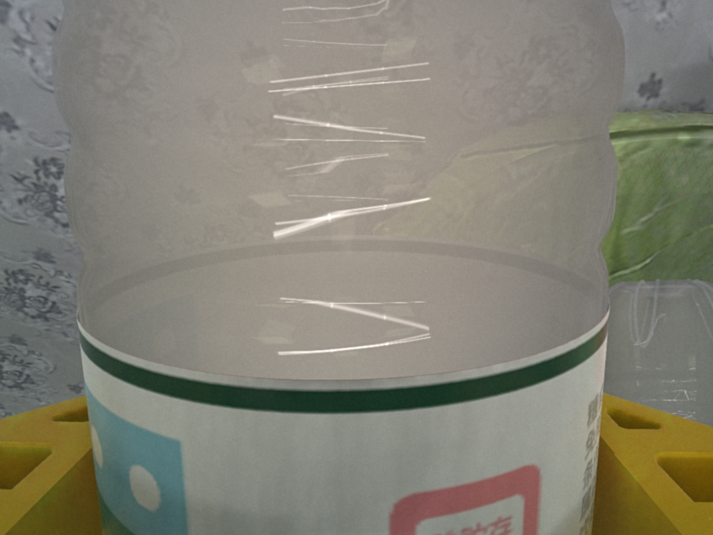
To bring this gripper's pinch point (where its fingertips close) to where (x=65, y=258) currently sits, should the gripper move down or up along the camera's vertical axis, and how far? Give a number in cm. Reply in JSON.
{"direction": "up", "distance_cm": 2.7}

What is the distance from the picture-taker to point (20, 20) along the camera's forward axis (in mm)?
247

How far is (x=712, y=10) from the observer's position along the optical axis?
275 mm

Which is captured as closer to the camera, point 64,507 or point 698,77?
point 64,507

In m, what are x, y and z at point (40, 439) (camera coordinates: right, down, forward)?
(-0.038, 0.021, 0.078)

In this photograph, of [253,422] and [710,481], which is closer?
[253,422]

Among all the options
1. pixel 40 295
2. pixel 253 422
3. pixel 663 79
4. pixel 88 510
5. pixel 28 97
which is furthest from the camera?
pixel 40 295

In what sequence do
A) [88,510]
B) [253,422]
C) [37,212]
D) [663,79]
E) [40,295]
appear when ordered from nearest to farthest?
[253,422]
[88,510]
[663,79]
[37,212]
[40,295]

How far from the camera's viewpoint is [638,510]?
6.8cm

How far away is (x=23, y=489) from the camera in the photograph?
6.7 cm

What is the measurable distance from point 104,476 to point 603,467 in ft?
0.187

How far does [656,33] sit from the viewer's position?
0.922 ft

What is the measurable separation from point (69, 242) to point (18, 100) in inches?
3.51

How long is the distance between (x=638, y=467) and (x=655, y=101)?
0.283m

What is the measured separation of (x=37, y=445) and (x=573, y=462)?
61 millimetres

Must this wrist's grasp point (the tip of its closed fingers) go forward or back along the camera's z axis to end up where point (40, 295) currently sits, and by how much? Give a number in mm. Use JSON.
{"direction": "forward", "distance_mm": 271}

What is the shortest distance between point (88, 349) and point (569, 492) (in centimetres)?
4.9

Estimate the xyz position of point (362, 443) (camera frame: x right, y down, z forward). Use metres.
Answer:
(0.000, 0.014, 0.051)

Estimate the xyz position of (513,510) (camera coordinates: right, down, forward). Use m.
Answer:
(0.014, 0.021, 0.057)

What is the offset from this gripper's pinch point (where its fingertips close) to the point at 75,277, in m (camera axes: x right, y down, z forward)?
(-0.158, -0.017, 0.263)

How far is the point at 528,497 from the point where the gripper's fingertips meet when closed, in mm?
45

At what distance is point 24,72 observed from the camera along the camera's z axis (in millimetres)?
264

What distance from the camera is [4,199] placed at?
0.314 meters

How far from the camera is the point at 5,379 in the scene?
432 mm

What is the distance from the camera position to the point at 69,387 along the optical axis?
44.8 cm

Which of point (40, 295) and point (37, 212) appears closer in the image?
point (37, 212)
